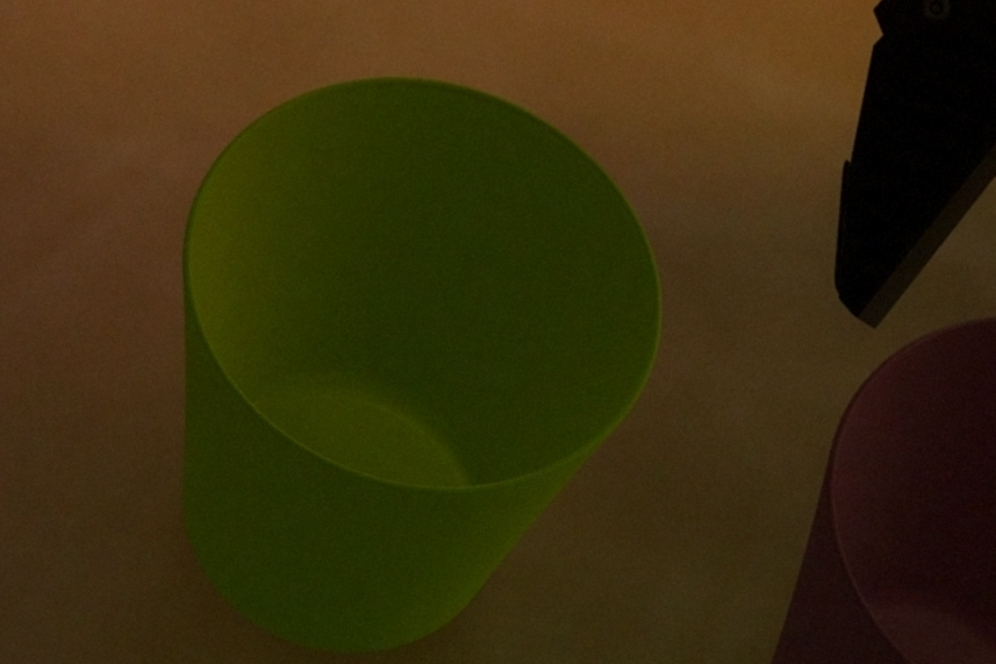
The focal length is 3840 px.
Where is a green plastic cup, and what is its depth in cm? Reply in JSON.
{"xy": [499, 312], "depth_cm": 68.4}
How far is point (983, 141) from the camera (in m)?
0.619
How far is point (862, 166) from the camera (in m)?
0.623
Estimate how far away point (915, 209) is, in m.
0.621
